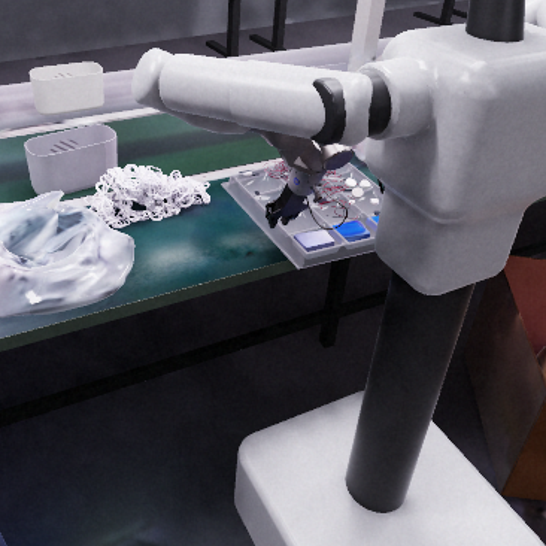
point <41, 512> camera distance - 1.5 meters
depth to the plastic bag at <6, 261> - 1.1 meters
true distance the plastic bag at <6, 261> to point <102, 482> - 0.8 meters
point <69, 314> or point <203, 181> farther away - point <203, 181>
